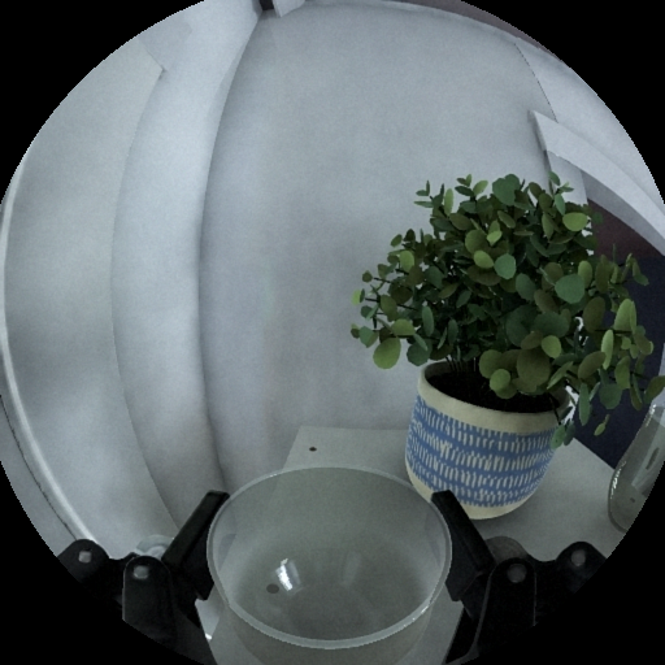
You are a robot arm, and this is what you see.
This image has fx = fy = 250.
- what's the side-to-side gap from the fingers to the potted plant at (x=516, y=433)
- right by 115 millimeters
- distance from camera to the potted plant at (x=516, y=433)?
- around 114 millimeters
